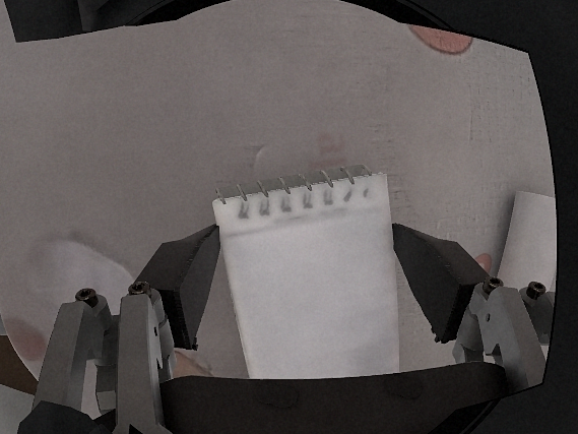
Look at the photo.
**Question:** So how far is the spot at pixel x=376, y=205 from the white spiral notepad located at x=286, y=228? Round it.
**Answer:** 4 centimeters

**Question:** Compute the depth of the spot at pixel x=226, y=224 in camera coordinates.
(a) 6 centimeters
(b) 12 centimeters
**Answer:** (b) 12 centimeters

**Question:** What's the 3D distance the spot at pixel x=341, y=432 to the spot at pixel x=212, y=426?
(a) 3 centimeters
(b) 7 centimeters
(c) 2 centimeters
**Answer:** (c) 2 centimeters

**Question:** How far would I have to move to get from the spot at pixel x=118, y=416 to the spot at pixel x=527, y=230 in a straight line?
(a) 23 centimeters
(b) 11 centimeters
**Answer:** (a) 23 centimeters

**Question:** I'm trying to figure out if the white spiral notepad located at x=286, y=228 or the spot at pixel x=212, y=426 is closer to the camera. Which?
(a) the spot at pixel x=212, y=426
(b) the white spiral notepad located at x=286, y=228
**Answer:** (a) the spot at pixel x=212, y=426

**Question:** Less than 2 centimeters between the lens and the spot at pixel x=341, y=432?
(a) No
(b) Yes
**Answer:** (a) No

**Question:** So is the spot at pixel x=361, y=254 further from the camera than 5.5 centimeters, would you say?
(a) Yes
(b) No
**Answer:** (a) Yes

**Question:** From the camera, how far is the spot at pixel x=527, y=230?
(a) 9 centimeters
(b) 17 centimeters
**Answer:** (b) 17 centimeters

